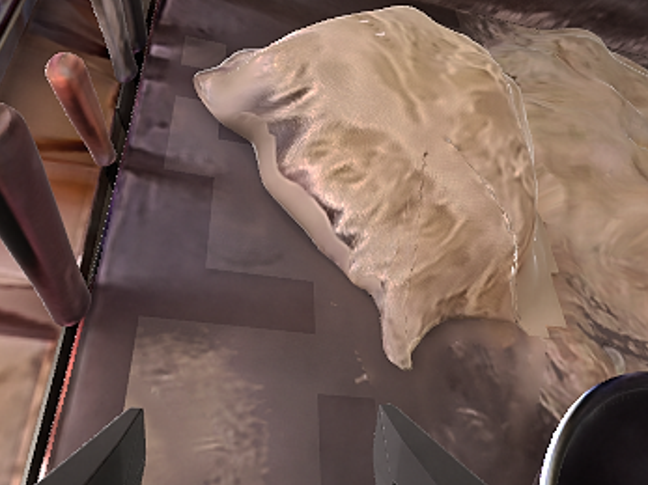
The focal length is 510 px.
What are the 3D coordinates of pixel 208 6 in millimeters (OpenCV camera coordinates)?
(-95, -193, 395)

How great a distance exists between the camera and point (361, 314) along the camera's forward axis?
30.7cm

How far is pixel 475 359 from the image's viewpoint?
320 millimetres

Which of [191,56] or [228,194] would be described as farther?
[191,56]

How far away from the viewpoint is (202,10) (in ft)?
1.281

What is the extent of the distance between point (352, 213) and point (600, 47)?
340mm

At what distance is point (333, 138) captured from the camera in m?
0.305

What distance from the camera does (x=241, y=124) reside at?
330 millimetres

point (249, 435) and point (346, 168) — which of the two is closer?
point (249, 435)

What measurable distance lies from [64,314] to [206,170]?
0.406 feet

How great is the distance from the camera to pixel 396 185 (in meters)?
0.299

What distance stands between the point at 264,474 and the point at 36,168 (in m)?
0.172

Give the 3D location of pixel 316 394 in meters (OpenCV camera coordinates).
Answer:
(-0.006, 0.079, 0.275)

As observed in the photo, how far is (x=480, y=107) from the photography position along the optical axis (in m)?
0.302

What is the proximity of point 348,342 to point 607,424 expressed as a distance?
0.133 metres

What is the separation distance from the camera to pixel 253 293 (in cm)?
28.9

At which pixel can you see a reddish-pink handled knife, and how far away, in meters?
[81, 96], 0.239 meters

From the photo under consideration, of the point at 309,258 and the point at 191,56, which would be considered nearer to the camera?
the point at 309,258
